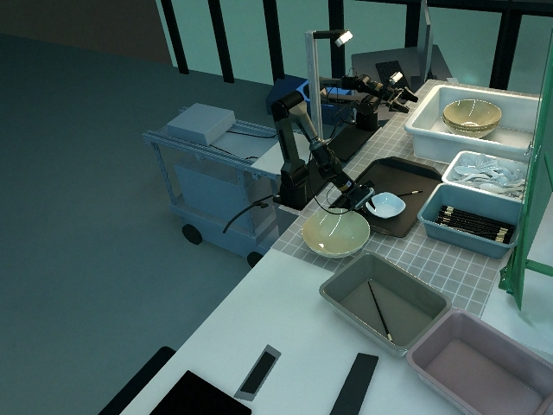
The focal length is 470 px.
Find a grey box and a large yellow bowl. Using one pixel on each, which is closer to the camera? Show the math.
Grey box: at (401, 293), depth ≈ 138.7 cm
Large yellow bowl: at (351, 227), depth ≈ 161.0 cm
Comparison: 138.7 < 161.0
Closer: grey box
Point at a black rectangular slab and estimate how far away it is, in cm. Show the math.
Location: (354, 379)
Edge pixels: (344, 381), (367, 391)
Span in pixels = √((367 - 344)² + (391 - 381)²) = 25 px
Physical span ≈ 6.0 cm
Depth = focal length × physical span / span in pixels = 470 × 6.0 / 25 = 112.8 cm
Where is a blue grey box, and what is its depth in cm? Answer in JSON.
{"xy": [433, 202], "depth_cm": 160.5}
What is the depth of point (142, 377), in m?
1.529
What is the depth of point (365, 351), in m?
1.279
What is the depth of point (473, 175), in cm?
167.4
